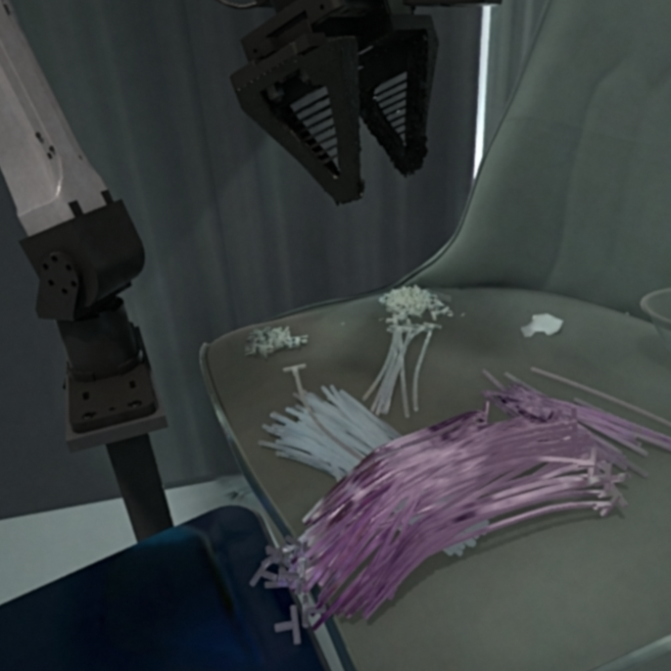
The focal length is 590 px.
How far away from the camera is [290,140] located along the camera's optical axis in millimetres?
331

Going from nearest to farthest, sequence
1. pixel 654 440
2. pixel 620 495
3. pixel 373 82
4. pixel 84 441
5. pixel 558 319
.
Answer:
pixel 620 495 → pixel 654 440 → pixel 373 82 → pixel 84 441 → pixel 558 319

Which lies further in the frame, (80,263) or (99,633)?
(80,263)

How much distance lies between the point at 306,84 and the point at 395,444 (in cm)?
20.0

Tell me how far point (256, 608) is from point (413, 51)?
39.1cm

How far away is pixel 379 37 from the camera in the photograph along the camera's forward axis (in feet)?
1.144

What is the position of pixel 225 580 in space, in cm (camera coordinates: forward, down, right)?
(43.5, 19.0, -8.5)

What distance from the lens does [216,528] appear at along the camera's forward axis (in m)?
0.488

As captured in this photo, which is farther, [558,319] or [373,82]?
[558,319]

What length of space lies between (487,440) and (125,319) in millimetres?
345

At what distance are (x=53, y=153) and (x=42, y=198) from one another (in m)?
0.035

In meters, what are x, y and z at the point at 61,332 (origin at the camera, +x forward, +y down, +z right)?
(0.506, -0.002, -0.242)

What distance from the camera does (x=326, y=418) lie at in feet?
1.363

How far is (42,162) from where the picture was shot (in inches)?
17.41

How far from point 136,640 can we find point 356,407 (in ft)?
0.744

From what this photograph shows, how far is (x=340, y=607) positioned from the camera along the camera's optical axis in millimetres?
282

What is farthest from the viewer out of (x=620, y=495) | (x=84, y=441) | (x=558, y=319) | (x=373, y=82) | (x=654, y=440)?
(x=558, y=319)

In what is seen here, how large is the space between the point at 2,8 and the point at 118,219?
162 mm

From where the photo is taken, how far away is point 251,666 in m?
0.367

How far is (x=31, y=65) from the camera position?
1.465 ft

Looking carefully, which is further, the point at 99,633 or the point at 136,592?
the point at 136,592

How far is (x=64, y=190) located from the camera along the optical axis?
44.9 centimetres

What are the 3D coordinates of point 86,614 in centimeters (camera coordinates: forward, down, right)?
(41.0, 20.9, -18.6)
